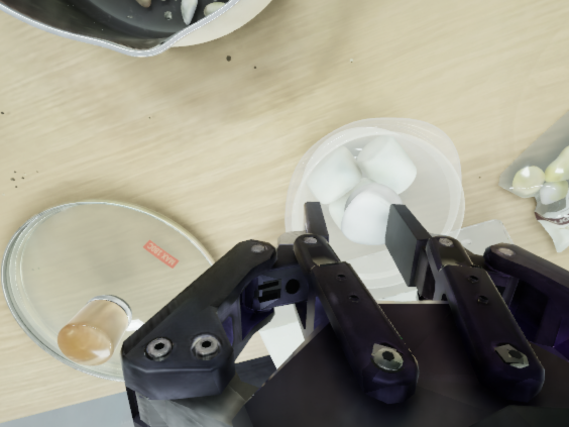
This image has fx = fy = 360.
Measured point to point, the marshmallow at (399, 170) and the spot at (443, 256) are 0.104 meters apart.
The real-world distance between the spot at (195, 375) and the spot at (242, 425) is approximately 0.014 meters.
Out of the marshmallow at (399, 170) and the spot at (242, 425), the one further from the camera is the marshmallow at (399, 170).
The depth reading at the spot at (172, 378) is 0.073 meters.
